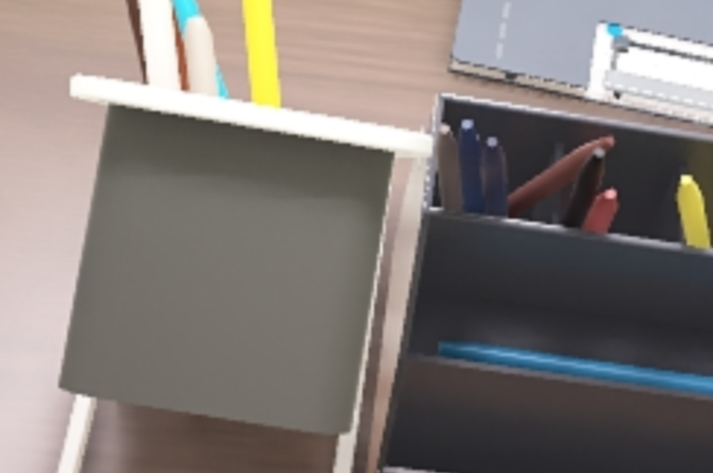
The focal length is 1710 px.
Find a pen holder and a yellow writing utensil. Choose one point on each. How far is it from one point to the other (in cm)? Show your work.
Pen holder: at (223, 249), depth: about 47.9 cm
Yellow writing utensil: at (685, 200), depth: about 49.8 cm
Difference in the image plane: about 13.2 cm
Depth difference = 49.8 - 47.9 = 1.9 cm
Straight-line distance = sqrt(difference in the image plane^2 + depth difference^2) = sqrt(13.2^2 + 1.9^2) = 13.3 cm
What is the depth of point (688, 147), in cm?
56.8
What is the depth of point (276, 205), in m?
0.482
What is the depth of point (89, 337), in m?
0.475
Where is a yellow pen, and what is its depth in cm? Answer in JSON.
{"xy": [258, 10], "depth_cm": 53.3}
